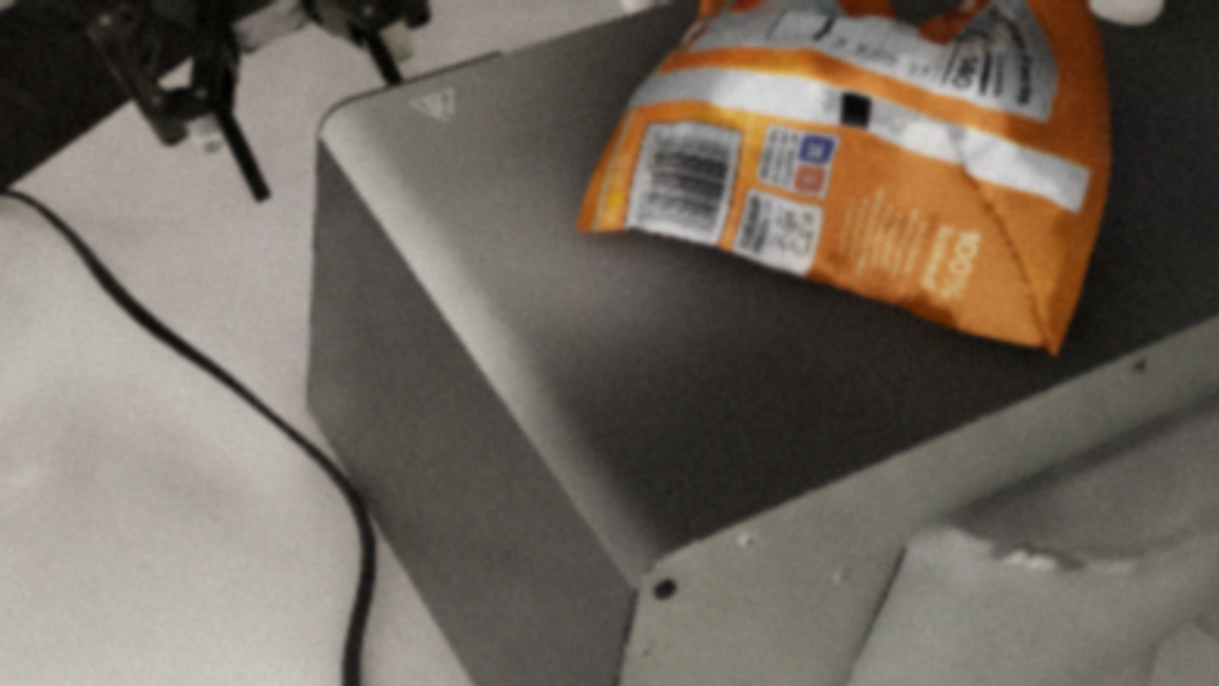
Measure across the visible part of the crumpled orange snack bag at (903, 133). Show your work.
Actual size: about 13.6 cm
Edge pixels: (658, 67), (1106, 188)
Size in the image = sqrt((1106 - 658)^2 + (188 - 67)^2) = 464 px
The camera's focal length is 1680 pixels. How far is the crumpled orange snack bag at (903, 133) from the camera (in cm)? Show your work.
Depth = focal length * actual size / size in the image = 1680 * 13.6 / 464 = 49.2 cm
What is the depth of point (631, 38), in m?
0.58
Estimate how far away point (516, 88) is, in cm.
55.9
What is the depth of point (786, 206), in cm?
50.2
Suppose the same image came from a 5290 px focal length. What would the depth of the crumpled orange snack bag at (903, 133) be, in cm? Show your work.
Depth = focal length * actual size / size in the image = 5290 * 13.6 / 464 = 155.1 cm
